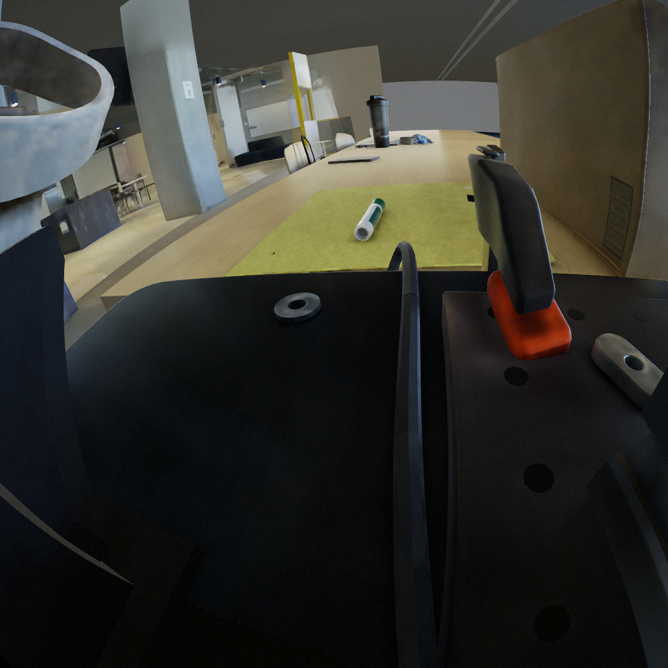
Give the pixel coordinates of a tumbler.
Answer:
[382,120]

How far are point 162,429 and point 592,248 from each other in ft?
1.258

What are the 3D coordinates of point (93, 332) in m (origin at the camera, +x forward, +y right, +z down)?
(0.141, -0.126, 0.000)

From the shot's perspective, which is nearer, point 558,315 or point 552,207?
point 558,315

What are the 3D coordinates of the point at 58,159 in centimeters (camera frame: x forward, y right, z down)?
(5.6, -7.3, -4.5)

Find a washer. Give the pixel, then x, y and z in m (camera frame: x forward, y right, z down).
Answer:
(302,313), at (0.118, -0.011, -0.007)

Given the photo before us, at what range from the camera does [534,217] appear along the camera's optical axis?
3.04 inches

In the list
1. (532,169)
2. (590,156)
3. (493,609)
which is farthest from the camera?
(532,169)

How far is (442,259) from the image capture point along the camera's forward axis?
274 millimetres

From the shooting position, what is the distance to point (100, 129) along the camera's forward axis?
7.0 cm

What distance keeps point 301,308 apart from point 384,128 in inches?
56.39

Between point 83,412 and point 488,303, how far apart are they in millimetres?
140

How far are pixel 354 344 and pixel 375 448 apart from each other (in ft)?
0.130

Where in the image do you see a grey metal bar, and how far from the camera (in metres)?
(618, 362), 0.054 metres

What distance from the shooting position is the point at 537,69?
28.6 cm

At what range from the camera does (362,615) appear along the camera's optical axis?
0.138ft

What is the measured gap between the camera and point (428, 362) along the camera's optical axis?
0.091 metres

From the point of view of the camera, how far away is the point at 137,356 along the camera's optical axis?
0.381ft

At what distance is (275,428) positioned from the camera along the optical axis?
0.264 ft

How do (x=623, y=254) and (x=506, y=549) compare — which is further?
(x=623, y=254)

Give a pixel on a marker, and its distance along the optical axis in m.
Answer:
(367, 221), 0.329 m
